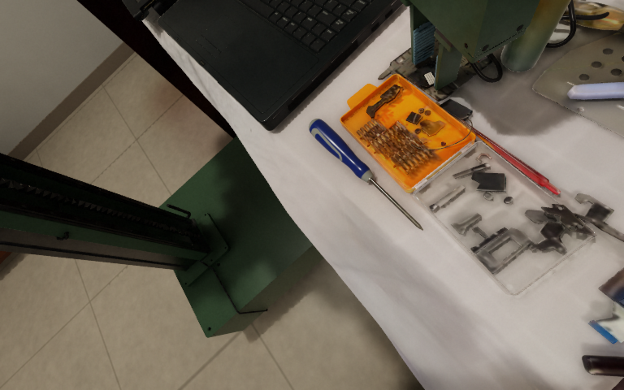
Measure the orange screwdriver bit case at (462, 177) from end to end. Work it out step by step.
Actual size ≈ 26.7 cm
Endpoints: (368, 83), (553, 268)
Size in pixels = √((553 − 368)² + (268 − 83)²) = 262 px
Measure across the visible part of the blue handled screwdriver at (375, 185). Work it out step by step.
Actual size ≈ 16.9 cm
Endpoints: (311, 121), (417, 227)
Size in pixels = √((417 − 311)² + (227 − 121)²) = 150 px
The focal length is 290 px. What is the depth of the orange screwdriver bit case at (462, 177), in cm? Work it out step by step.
Depth = focal length × actual size ÷ size in pixels = 290 × 26.7 ÷ 262 = 29.6 cm
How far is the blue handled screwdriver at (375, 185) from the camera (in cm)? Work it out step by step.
Depth = focal length × actual size ÷ size in pixels = 290 × 16.9 ÷ 150 = 32.7 cm
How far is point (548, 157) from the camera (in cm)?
27.8
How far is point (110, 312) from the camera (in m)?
1.298
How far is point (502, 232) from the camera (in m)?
0.265
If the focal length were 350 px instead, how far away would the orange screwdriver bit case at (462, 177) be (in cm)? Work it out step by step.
Depth = focal length × actual size ÷ size in pixels = 350 × 26.7 ÷ 262 = 35.7 cm
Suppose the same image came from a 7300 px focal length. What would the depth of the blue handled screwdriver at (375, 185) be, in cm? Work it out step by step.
Depth = focal length × actual size ÷ size in pixels = 7300 × 16.9 ÷ 150 = 822.5 cm
